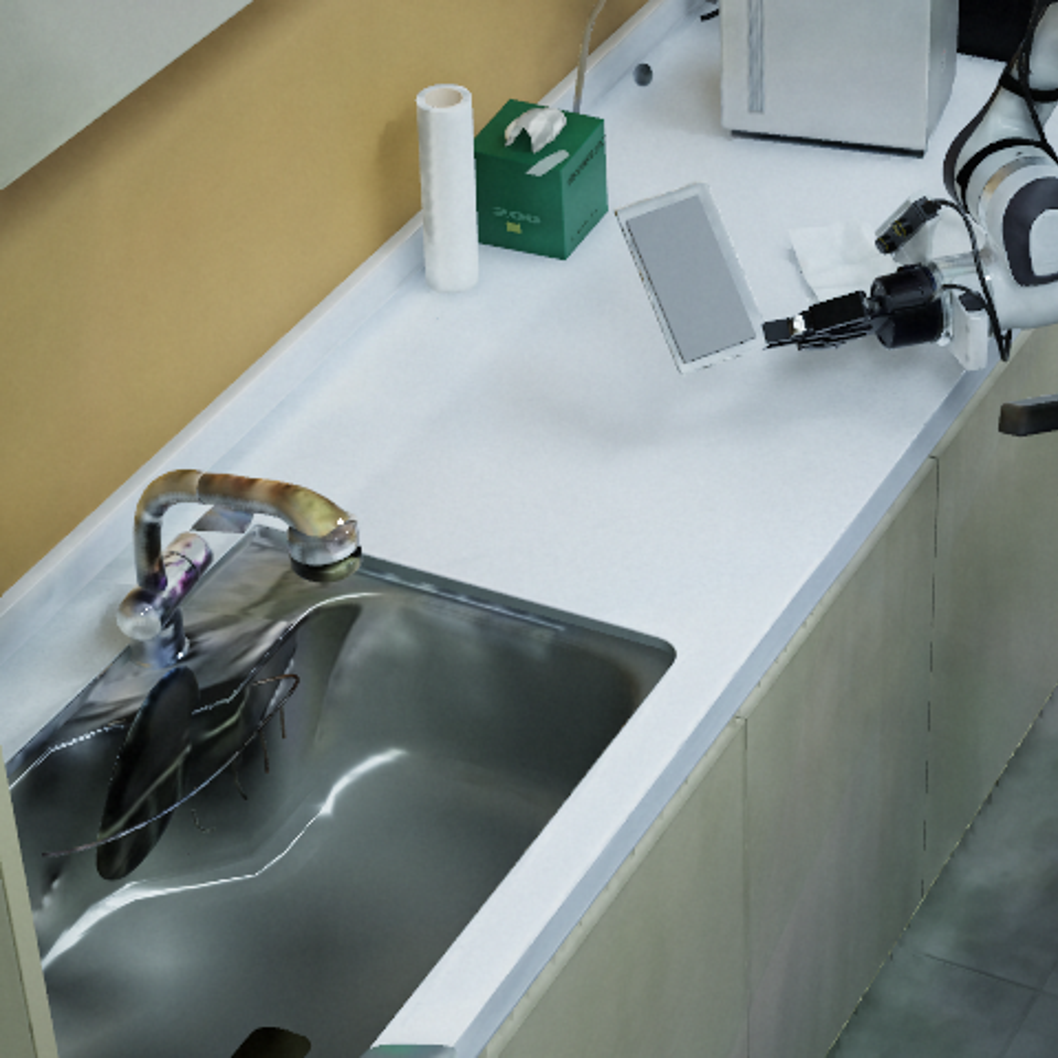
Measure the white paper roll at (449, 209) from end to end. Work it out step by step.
Actual span ~ 22.4 cm
Endpoints: (443, 84), (454, 293)
Span in pixels = sqrt((454 - 443)**2 + (293 - 84)**2) = 209 px
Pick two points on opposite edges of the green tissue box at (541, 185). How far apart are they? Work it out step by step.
Actual span ~ 16.1 cm
Endpoints: (541, 105), (541, 255)
Span in pixels = 255 - 105 = 150 px
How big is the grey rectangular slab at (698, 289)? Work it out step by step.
Actual span ~ 17.7 cm
Endpoints: (660, 194), (727, 361)
Span in pixels = sqrt((727 - 660)**2 + (361 - 194)**2) = 180 px
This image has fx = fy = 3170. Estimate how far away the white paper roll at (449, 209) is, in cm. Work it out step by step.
Distance from the camera = focal length * actual span / span in pixels = 3170 * 22.4 / 209 = 339.8 cm
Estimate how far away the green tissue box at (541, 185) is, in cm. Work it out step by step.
Distance from the camera = focal length * actual span / span in pixels = 3170 * 16.1 / 150 = 340.2 cm
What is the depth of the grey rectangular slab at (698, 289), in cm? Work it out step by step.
Distance from the camera = focal length * actual span / span in pixels = 3170 * 17.7 / 180 = 311.7 cm
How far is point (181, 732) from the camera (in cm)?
280.9
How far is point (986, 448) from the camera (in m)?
3.407
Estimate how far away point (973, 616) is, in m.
3.519
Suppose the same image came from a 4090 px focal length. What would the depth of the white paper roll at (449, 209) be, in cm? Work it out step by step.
Distance from the camera = focal length * actual span / span in pixels = 4090 * 22.4 / 209 = 438.4 cm
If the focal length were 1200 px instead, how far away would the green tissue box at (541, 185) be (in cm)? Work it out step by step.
Distance from the camera = focal length * actual span / span in pixels = 1200 * 16.1 / 150 = 128.8 cm
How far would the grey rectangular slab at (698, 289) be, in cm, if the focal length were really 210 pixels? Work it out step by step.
Distance from the camera = focal length * actual span / span in pixels = 210 * 17.7 / 180 = 20.6 cm
